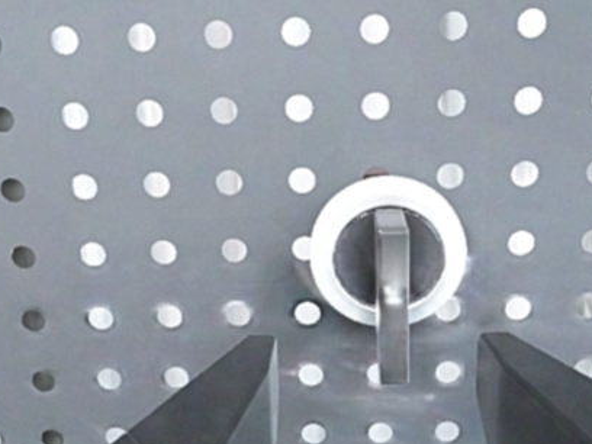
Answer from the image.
Q1. Out of pixel (214, 3) and pixel (218, 312), which is closer in?
A1. pixel (214, 3)

Q2. Please compute the straight-line distance between the rotary switch at (366, 251) and pixel (153, 208). (in mm) Number only.
A2. 48

Q3. For this image, determine the depth of pixel (511, 222). (in mm) Number only.
A3. 162

Q4. Say the depth of pixel (21, 70). (in mm) Number only.
A4. 155

Q5. How far into the scene is the rotary switch at (366, 251), counting from the camera (mm)? Number only.
A5. 159

Q6. What is the direct line distance between pixel (511, 222) and pixel (270, 79) (mm)? Number only.
A6. 61

Q7. Depth to pixel (422, 55), please. (in mm) Number only.
A7. 150

Q8. How far is pixel (153, 208) from where the picture was taken (mm)? Number only.
A8. 165

